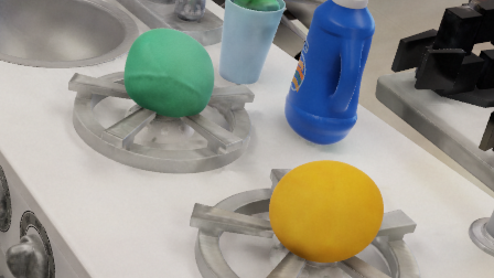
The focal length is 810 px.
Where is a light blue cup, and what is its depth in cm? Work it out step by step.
Position in the image: (250, 40)
Edge pixels: (222, 33), (273, 40)
Span in the image = sqrt((273 - 222)^2 + (40 - 33)^2) = 51 px
Actual span ≈ 4.1 cm
Depth = focal length * actual span / span in the image = 810 * 4.1 / 51 = 65.1 cm
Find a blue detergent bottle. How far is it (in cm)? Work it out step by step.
Position in the image: (332, 46)
Edge pixels: (312, 143), (346, 7)
Span in the image = sqrt((346 - 312)^2 + (143 - 7)^2) = 140 px
Actual span ≈ 10.0 cm
Depth = focal length * actual span / span in the image = 810 * 10.0 / 140 = 57.9 cm
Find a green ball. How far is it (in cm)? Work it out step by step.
Position in the image: (184, 66)
Edge pixels: (125, 61), (213, 83)
Span in the image = sqrt((213 - 125)^2 + (83 - 61)^2) = 91 px
Actual span ≈ 6.3 cm
Depth = focal length * actual span / span in the image = 810 * 6.3 / 91 = 56.1 cm
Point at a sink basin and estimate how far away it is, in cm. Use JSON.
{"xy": [77, 33], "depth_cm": 78.5}
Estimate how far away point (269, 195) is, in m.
0.52
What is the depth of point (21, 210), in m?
0.55
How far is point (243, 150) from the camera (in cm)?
58.1
